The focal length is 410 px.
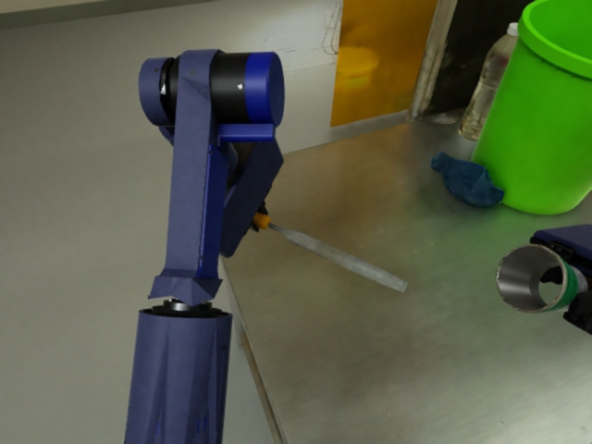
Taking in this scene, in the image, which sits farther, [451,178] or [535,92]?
[451,178]

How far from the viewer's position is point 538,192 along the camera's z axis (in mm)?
814

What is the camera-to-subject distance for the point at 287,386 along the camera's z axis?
61.7 centimetres

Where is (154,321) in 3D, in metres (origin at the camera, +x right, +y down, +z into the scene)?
(-0.091, 0.063, 0.263)

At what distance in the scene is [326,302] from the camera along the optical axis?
2.331 feet

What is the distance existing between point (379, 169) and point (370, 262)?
261 millimetres

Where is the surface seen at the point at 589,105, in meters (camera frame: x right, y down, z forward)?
(0.469, -0.186, 0.658)

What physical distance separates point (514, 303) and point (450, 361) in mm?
334

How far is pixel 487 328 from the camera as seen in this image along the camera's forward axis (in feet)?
2.251

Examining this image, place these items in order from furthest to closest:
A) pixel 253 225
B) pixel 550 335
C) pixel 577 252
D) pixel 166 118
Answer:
pixel 550 335, pixel 253 225, pixel 577 252, pixel 166 118

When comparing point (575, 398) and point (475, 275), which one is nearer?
point (575, 398)

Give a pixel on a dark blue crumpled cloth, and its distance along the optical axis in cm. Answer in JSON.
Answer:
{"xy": [480, 187], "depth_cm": 84.4}

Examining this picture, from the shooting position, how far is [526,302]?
36.3cm

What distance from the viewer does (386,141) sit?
1000 mm

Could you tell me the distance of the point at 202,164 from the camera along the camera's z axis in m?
0.284

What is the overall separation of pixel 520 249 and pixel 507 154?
1.719ft

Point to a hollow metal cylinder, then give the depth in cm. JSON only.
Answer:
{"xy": [528, 272], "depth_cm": 37.7}

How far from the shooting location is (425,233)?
2.678 ft

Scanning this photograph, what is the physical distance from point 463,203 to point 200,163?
0.725 meters
